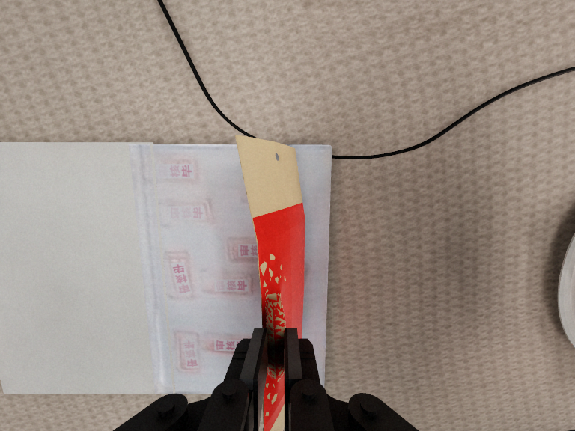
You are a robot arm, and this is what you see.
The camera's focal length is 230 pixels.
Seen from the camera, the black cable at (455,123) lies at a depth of 17.3 centimeters.
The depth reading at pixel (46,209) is 17.8 centimeters.
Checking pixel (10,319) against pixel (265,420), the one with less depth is pixel (265,420).
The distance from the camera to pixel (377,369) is 21.1 centimeters.
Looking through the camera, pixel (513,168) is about 18.2 centimeters away.
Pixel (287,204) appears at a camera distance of 14.6 centimeters.
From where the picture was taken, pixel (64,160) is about 17.2 centimeters away.
